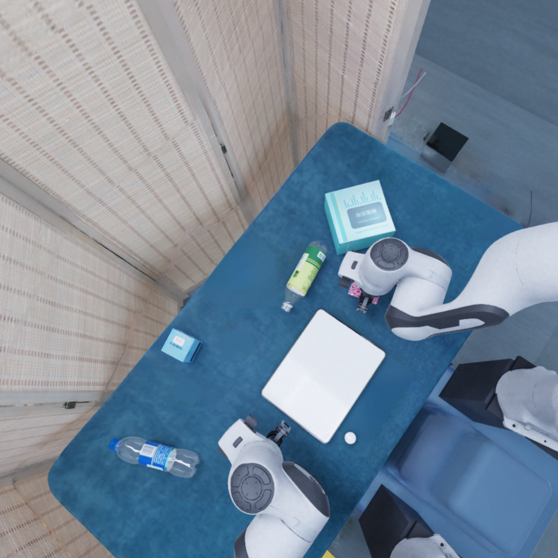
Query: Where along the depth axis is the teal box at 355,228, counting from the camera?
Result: approximately 104.4 centimeters
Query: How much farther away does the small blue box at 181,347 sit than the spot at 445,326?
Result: approximately 34.3 centimeters
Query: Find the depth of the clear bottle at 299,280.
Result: approximately 105.2 centimeters
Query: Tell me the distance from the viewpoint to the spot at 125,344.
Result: approximately 127.7 centimeters
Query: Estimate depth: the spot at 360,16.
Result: approximately 97.2 centimeters
